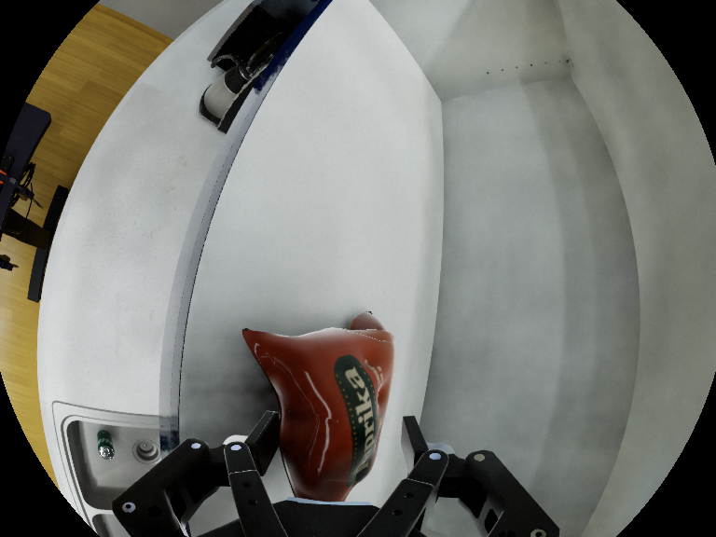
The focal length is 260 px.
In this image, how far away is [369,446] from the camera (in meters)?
0.11

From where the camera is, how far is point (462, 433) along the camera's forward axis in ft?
0.95

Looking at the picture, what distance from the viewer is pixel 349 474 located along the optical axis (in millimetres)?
99

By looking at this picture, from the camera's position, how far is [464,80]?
400 mm

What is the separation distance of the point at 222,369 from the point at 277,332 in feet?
0.14

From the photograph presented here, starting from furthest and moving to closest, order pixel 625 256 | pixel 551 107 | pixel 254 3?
pixel 254 3
pixel 551 107
pixel 625 256

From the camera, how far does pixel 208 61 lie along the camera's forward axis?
0.60 metres

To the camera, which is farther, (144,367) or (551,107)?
(144,367)

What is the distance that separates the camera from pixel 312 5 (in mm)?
560

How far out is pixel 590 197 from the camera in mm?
256

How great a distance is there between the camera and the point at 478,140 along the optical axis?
0.40 meters

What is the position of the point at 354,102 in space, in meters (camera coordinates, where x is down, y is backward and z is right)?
(-0.171, -0.225, -0.003)

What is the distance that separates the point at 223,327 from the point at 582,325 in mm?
381

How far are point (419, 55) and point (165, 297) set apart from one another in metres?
0.85

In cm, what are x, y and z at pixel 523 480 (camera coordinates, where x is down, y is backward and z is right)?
(28.8, -21.0, 22.4)

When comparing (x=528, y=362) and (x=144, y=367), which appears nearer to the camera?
(x=528, y=362)

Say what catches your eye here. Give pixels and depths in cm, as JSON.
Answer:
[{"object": "red chip bag", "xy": [328, 385], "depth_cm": 10.5}, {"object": "coffee carafe", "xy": [227, 83], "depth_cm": 55.2}]

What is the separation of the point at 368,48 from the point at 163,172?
656 mm
